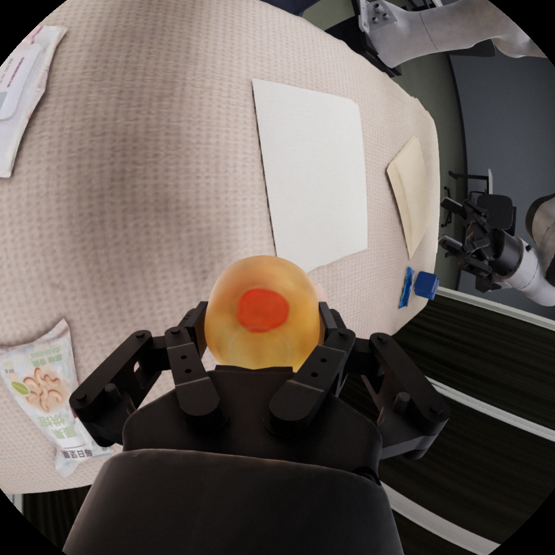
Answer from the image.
**Question:** Where along the depth axis is the cream paper seen at x=404, y=167, counting from the camera?
[A] 19.3in
[B] 12.1in
**Answer:** A

**Question:** What is the depth value of the blue cube seen at x=426, y=279?
[A] 17.3in
[B] 25.2in
**Answer:** B

**Question:** How far back from the lens is the surface at x=120, y=106?
[A] 13.5in
[B] 1.3in
[C] 2.9in
[D] 6.3in
**Answer:** D

